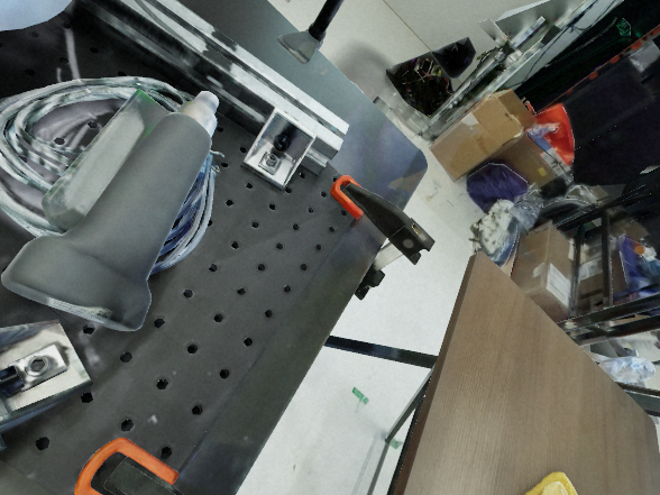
Would you say the point at (628, 464) or the point at (403, 265) is farther from the camera? Answer in a sentence.
=> Seen from the camera, of the point at (628, 464) and the point at (403, 265) the further one is the point at (403, 265).
What distance is the point at (130, 79) from the camera at, in mm? Tell me briefly.
=> From the lens, the point at (130, 79) is about 273mm away.
what depth is the point at (308, 124) at
Answer in mm. Answer in a sentence.
=> As far as I can tell, the point at (308, 124) is 311mm from the camera.
Looking at this photo, what's the depth of the point at (399, 319), in mm? Answer in a sentence.
=> In this image, the depth of the point at (399, 319) is roughly 1386mm.
From where this photo was taken, how far away is the point at (207, 302), in mm? Tell me briefly.
=> The camera is separated from the point at (207, 302) by 246mm.
Taking depth into account, what's the distance between the point at (130, 79) and the point at (403, 265), in mm? Tell me briefly.
=> The point at (130, 79) and the point at (403, 265) are 1341mm apart.
